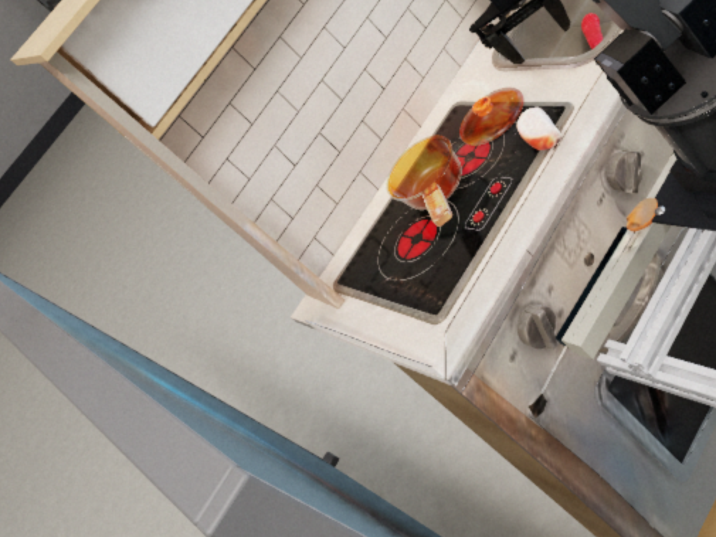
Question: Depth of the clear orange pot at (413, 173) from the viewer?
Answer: 41.6 in

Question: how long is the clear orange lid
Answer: 3.3 in

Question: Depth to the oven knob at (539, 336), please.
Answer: 34.5 in

